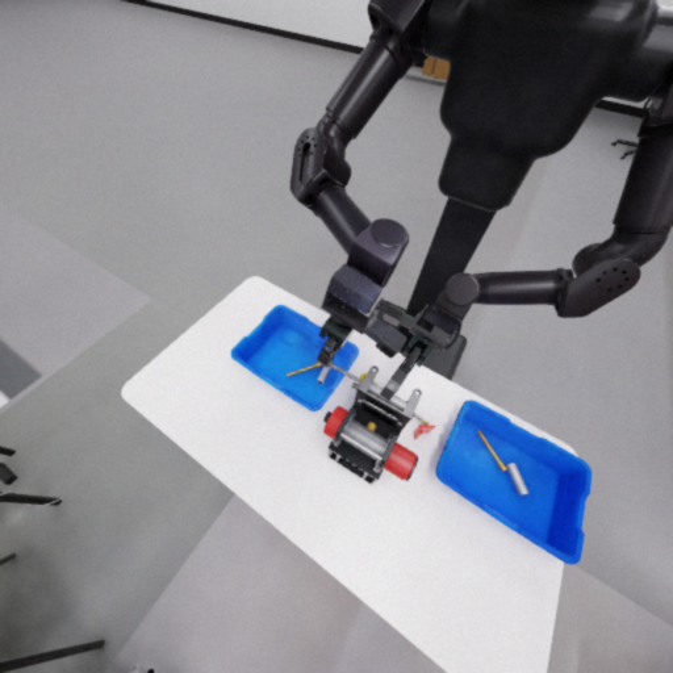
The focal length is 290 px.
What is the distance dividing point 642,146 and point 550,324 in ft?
5.940

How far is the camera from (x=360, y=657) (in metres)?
1.077

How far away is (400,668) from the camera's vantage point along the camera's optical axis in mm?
1066

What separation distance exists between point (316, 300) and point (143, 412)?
1366 mm

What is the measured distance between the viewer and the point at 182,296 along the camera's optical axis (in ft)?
6.588

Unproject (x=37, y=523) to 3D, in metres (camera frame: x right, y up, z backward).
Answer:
(-1.323, -0.829, -1.269)

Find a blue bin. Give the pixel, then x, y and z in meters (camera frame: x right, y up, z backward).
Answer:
[557,477], at (0.579, -0.369, -0.749)

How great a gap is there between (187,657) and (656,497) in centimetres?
219.1

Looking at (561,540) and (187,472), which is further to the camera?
(187,472)

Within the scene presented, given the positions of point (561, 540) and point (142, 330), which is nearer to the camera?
point (561, 540)

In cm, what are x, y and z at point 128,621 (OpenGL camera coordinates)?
(-80.6, -110.2, -111.0)

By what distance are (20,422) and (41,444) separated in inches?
7.94

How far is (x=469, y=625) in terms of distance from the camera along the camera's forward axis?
592mm

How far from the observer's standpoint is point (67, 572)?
1.183 m

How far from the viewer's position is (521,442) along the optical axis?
766 millimetres

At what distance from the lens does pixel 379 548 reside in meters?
0.657

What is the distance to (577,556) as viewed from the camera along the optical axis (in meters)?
0.597

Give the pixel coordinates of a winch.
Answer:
[359,440]

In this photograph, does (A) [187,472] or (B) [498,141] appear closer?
(B) [498,141]
